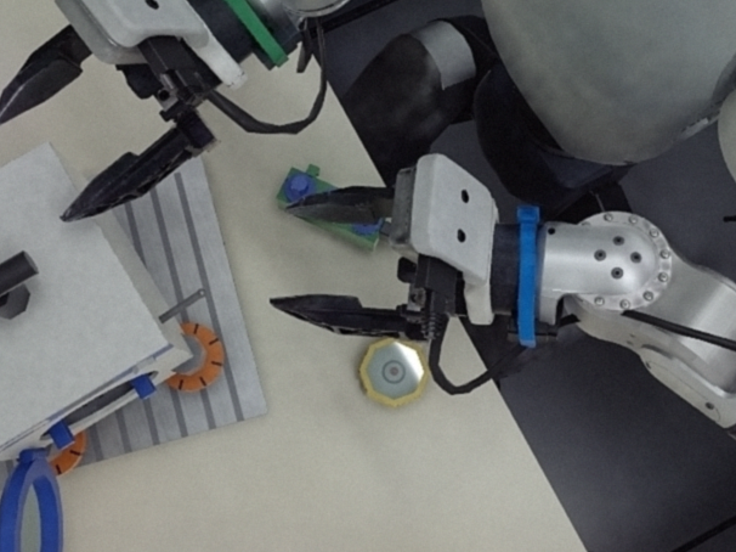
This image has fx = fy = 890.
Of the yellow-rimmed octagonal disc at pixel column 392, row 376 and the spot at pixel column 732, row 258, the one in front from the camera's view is the yellow-rimmed octagonal disc at pixel column 392, row 376.
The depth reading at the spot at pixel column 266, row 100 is 0.683 meters.
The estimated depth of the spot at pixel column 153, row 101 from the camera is 0.679 meters.
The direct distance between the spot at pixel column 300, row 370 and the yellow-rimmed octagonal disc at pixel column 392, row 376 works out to 0.067 meters.
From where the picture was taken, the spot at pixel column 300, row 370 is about 0.640 meters away.
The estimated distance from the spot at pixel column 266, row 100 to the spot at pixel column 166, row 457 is 0.275 meters.
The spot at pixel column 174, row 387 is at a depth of 0.604 meters.
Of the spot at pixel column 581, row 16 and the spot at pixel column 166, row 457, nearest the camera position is the spot at pixel column 581, row 16.
